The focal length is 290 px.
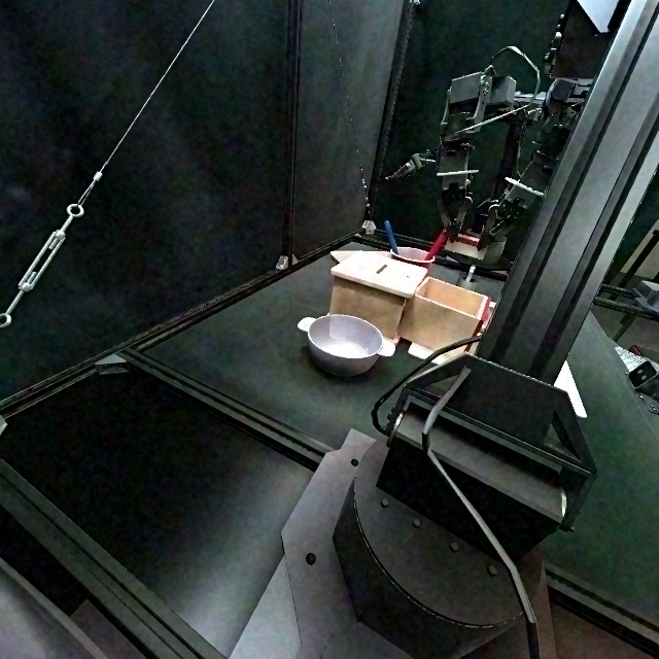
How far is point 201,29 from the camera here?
403 millimetres

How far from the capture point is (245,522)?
0.270 metres

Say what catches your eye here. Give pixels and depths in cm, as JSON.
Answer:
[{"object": "grey bowl", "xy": [332, 341], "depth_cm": 51.2}]

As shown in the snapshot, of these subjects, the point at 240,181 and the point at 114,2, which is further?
the point at 240,181

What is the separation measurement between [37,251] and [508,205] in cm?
64.4

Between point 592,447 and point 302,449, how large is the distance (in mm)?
394

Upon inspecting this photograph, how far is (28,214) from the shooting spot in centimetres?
31.1

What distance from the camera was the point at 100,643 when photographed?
0.696m

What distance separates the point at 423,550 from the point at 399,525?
0.018m

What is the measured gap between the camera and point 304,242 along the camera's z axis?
0.860 meters

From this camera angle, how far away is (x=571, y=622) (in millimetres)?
239

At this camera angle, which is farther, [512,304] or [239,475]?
[239,475]

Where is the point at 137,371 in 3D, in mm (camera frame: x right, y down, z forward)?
(-264, 57, 403)

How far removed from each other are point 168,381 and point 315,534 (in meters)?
0.257

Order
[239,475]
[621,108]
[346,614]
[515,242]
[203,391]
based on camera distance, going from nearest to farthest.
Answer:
[621,108]
[346,614]
[239,475]
[203,391]
[515,242]

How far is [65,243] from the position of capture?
348mm

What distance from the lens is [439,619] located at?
0.513 feet

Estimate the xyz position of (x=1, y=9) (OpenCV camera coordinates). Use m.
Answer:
(-0.282, -0.275, 0.252)
